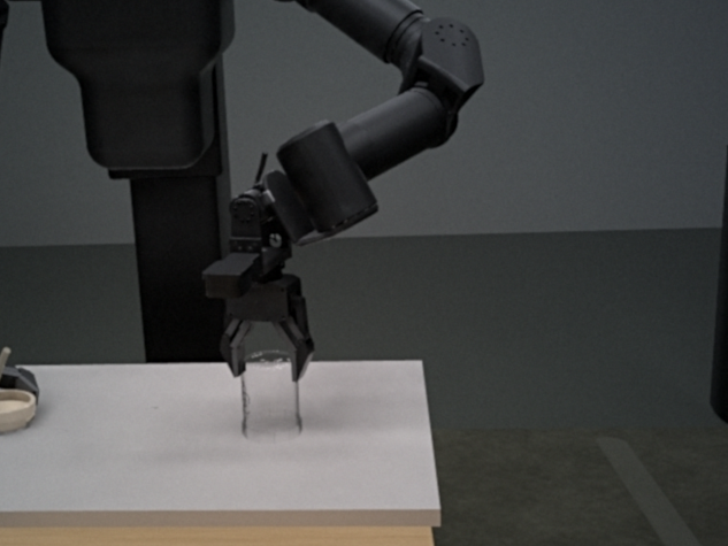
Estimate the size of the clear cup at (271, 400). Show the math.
Physical size ≈ 11.7 cm
Edges: (270, 350), (272, 443)
Size in pixels = √((272 - 270)² + (443 - 350)²) = 93 px
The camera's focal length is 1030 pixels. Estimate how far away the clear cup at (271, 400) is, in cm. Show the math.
Depth = focal length × physical size / size in pixels = 1030 × 11.7 / 93 = 129.6 cm
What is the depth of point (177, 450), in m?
1.266
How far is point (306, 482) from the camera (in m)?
1.161
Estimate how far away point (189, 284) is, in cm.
176.8
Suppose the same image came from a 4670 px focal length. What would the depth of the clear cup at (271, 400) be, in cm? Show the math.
Depth = focal length × physical size / size in pixels = 4670 × 11.7 / 93 = 587.5 cm
